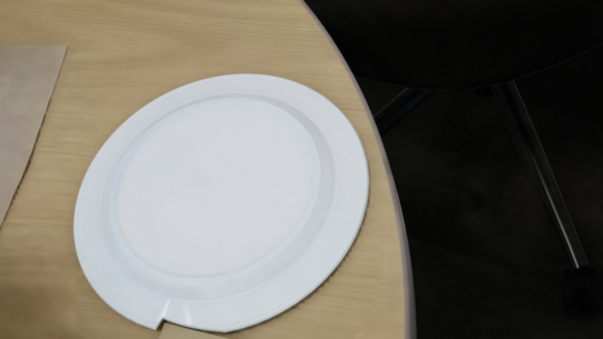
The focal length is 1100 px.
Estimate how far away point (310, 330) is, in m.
0.63
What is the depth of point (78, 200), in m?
0.70
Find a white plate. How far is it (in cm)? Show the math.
Pixel: (264, 200)
Endpoints: (84, 272), (358, 135)
Span in pixels = √((358 - 84)² + (272 - 135)²) = 306 px
Real span ≈ 18.8 cm
Distance from the camera = focal length × real span / span in pixels = 1100 × 18.8 / 306 = 67.6 cm
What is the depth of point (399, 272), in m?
0.63
